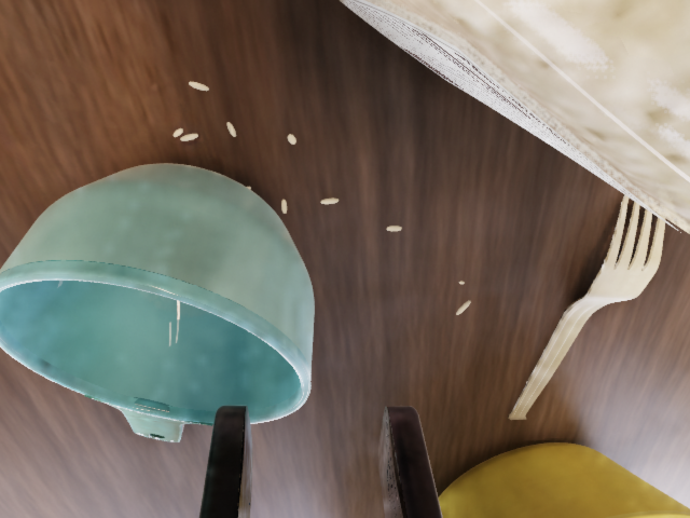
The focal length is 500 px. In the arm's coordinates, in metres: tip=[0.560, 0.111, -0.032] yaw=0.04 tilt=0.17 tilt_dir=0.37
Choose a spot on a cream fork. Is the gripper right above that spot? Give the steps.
Cream fork: at (637, 276)
Going straight down, the gripper lands at: (303, 378)
Offset right in the picture: about 0.160 m
Offset up in the picture: about -0.031 m (as if seen from straight overhead; perspective puts the point's pixel above the landing spot)
Picture right, in the arm's axes = (cos(yaw), sin(yaw)) = (cos(0.04), sin(0.04)) = (0.999, 0.040)
Picture up, in the arm's axes = (-sin(yaw), cos(yaw)) = (-0.040, 0.999)
Move = offset right * picture right + offset up * picture up = 0.160 * (0.999, 0.040) + (-0.031) * (-0.040, 0.999) = (0.161, -0.025) m
New position = tip + move = (0.560, 0.111) + (0.161, -0.025) = (0.721, 0.086) m
Length of the move = sqrt(0.161^2 + (-0.025)^2) = 0.163 m
Lined up (within 0.02 m)? 0.163 >= 0.02, so no
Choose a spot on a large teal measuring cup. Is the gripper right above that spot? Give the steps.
Large teal measuring cup: at (88, 296)
Going straight down, the gripper lands at: (303, 378)
Offset right in the picture: about -0.065 m
Offset up in the picture: about -0.011 m (as if seen from straight overhead; perspective puts the point's pixel above the landing spot)
Picture right, in the arm's axes = (cos(yaw), sin(yaw)) = (cos(0.04), sin(0.04)) = (0.999, 0.040)
Picture up, in the arm's axes = (-sin(yaw), cos(yaw)) = (-0.040, 0.999)
Move = offset right * picture right + offset up * picture up = -0.065 * (0.999, 0.040) + (-0.011) * (-0.040, 0.999) = (-0.064, -0.014) m
New position = tip + move = (0.560, 0.111) + (-0.064, -0.014) = (0.496, 0.097) m
Length of the move = sqrt((-0.064)^2 + (-0.014)^2) = 0.066 m
Lined up (within 0.02 m)? 0.066 >= 0.02, so no
